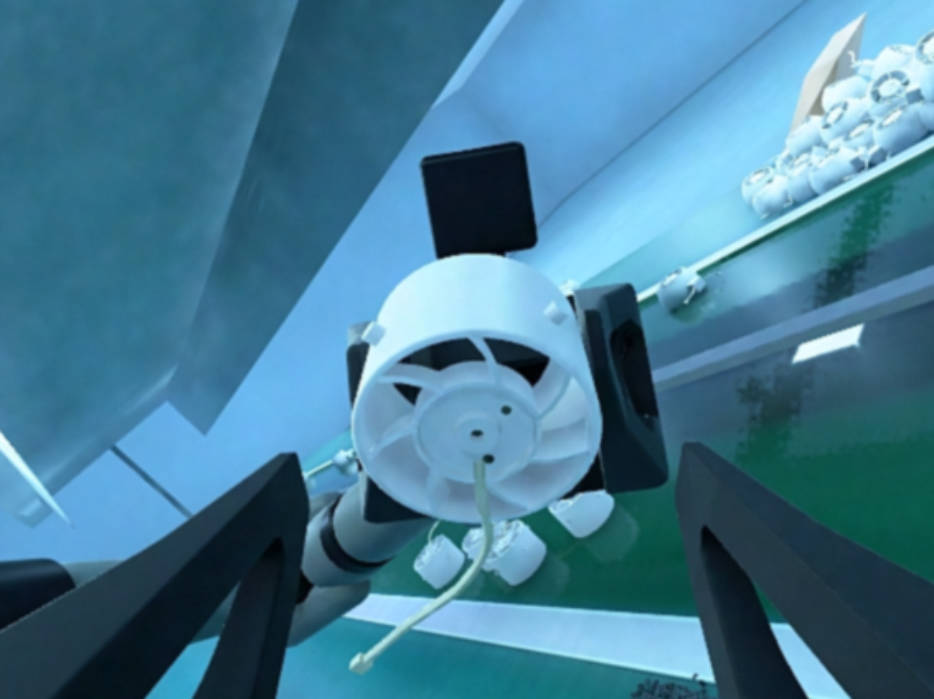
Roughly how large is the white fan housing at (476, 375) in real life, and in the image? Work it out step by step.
Actual size ~ 5.9 cm
Endpoints: (476, 254), (476, 522)
Size in pixels = 522 - 254 = 268 px
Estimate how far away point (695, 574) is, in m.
0.11
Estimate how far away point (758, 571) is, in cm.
8.4
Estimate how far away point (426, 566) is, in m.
0.72
